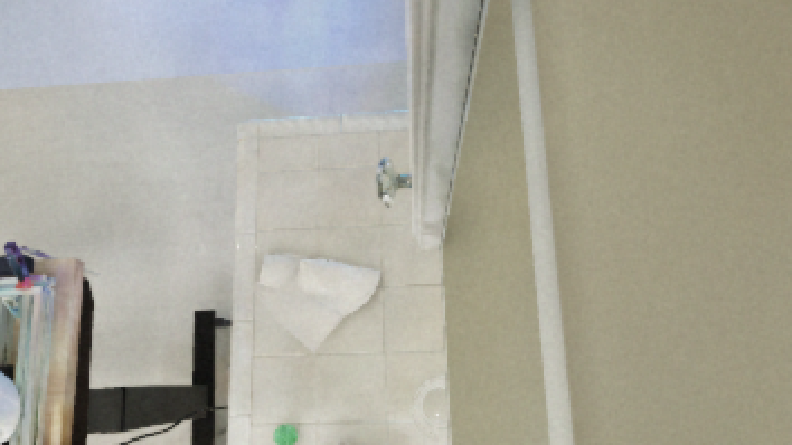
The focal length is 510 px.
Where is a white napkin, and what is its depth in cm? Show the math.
Position in the image: (325, 296)
Opposite edges: (285, 252), (347, 315)
Size in pixels = sqrt((347 - 285)**2 + (315 - 252)**2) = 88 px
Actual size ~ 15.6 cm
Distance from the camera = focal length * actual size / size in pixels = 510 * 15.6 / 88 = 90.4 cm
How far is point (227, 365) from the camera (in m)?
1.784
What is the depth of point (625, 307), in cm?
9.8
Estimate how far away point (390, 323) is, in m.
0.851
